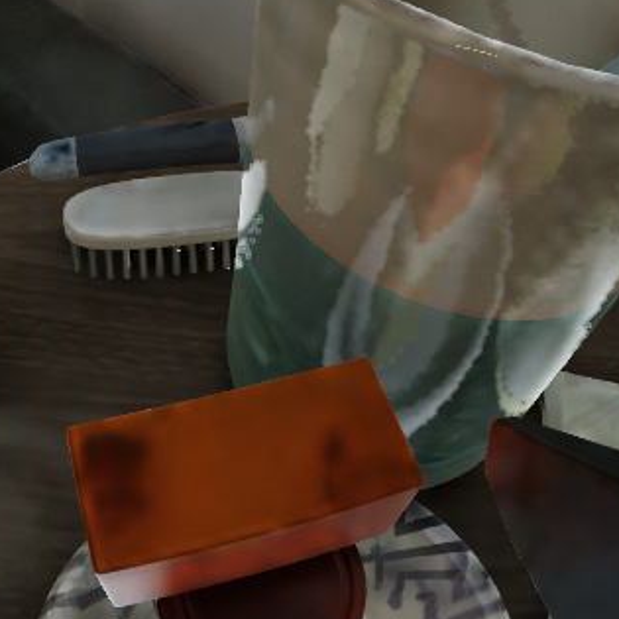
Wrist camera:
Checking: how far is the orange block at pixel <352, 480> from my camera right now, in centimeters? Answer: ~11.8 centimeters.
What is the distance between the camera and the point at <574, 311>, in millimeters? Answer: ~167 millimeters.
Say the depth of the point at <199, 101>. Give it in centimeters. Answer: ~113.0 centimeters.
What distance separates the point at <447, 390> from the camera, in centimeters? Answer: ~19.2 centimeters.
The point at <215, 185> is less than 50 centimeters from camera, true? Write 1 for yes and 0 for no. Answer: 1
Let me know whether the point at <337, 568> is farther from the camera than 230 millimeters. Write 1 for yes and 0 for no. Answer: 0
